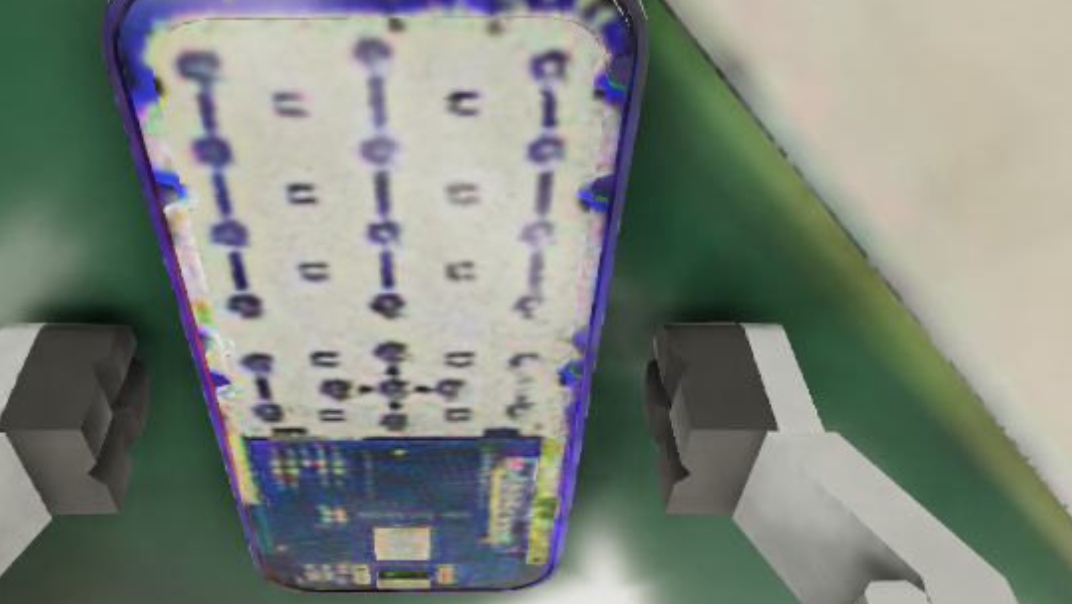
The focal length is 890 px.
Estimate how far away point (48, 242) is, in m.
0.107
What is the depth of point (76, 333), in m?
0.107
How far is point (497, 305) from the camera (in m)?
0.100
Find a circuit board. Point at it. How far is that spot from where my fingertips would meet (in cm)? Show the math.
Where the fingertips would meet: pixel (395, 346), depth ≈ 11.7 cm
Circuit board: pixel (435, 100), depth ≈ 8.2 cm
Ahead = object depth - fingertip depth = 8.2 - 11.7 = -3.5 cm
Right of the fingertips ≈ 0.5 cm
Down from the fingertips ≈ -2.9 cm
Straight-line distance = sqrt(ahead^2 + right^2 + down^2) = sqrt((-3.5)^2 + 0.5^2 + (-2.9)^2) = 4.6 cm
